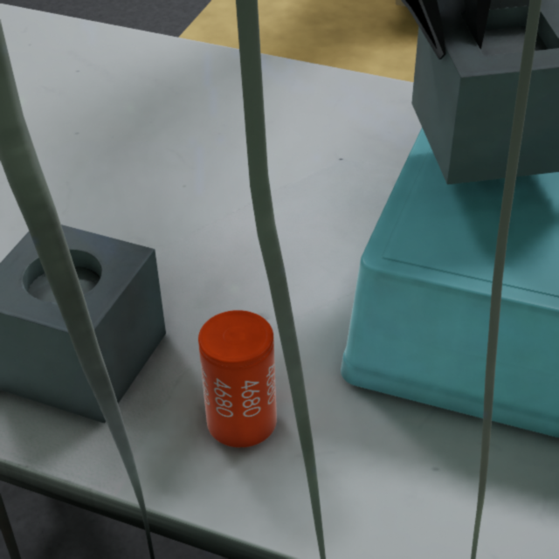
In camera coordinates, the orange cylinder near x=248, y=382 has a depth of 656 millimetres.
In this image, the depth of pixel x=203, y=551 is roughly 1526 millimetres.
The distance from the camera to pixel x=19, y=77 is 1037 millimetres.
The range from the camera to pixel x=433, y=512 is 657 millimetres.
In the real scene, pixel x=19, y=77 and the orange cylinder near x=248, y=382 are separated by 513 millimetres, point to point.
A straight line from pixel x=557, y=402 to pixel x=203, y=551 would be 944 millimetres long.
The estimated depth of pixel x=305, y=32 from the camera is 1138 millimetres.
The photo places pixel x=557, y=402 at a depth of 679 millimetres.
